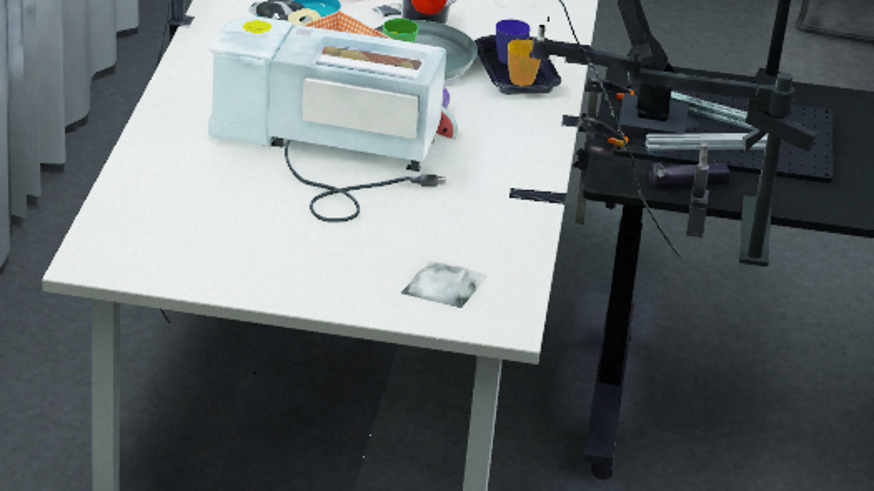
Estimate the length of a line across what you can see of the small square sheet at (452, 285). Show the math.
Real span ≈ 11.7 cm
Opposite edges: (414, 276), (475, 291)
Span in pixels = √((475 - 414)² + (291 - 276)²) = 63 px
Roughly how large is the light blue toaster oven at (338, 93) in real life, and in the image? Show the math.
Real span ≈ 46.4 cm
Opposite edges: (213, 72), (441, 111)
Span in pixels = √((441 - 213)² + (111 - 72)²) = 231 px
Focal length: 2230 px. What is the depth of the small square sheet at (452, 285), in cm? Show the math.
Depth = focal length · real span / span in pixels = 2230 · 11.7 / 63 = 414.1 cm
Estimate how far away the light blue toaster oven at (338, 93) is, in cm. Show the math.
Depth = focal length · real span / span in pixels = 2230 · 46.4 / 231 = 447.9 cm
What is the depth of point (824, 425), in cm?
514.5
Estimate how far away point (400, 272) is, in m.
4.17
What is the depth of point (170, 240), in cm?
421.4
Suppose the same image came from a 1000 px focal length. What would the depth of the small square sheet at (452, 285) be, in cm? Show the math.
Depth = focal length · real span / span in pixels = 1000 · 11.7 / 63 = 185.7 cm
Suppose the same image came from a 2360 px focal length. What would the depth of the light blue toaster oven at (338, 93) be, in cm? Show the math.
Depth = focal length · real span / span in pixels = 2360 · 46.4 / 231 = 474.0 cm
